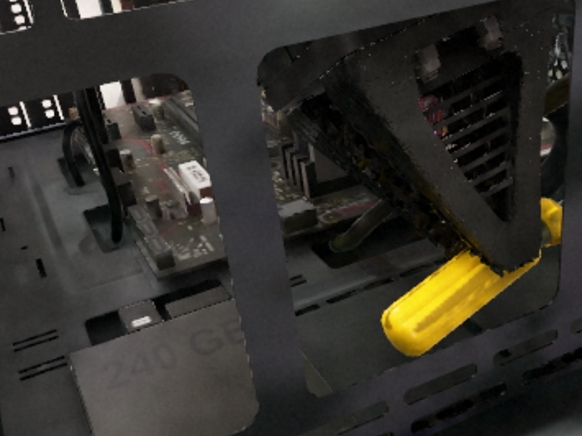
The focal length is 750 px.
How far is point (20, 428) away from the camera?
0.795 ft

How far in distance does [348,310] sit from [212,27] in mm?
160

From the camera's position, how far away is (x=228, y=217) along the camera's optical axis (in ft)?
0.48

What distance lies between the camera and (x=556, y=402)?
0.651ft

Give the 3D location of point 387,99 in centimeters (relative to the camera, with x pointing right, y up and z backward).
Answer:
(2.5, 3.0, -19.2)

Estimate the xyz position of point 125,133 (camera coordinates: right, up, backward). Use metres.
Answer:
(-0.098, 0.050, -0.472)

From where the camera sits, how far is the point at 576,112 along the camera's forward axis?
0.17 metres

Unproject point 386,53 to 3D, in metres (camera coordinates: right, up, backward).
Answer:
(0.024, 0.041, -0.190)

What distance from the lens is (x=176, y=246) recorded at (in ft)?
1.07

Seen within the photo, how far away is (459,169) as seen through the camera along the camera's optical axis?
208 mm

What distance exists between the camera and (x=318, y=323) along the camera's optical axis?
270mm

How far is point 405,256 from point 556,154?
0.297 ft

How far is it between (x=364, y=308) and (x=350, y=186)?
9.6 centimetres

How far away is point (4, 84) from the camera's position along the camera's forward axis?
0.408 feet

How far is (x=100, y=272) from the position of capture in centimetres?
32.9
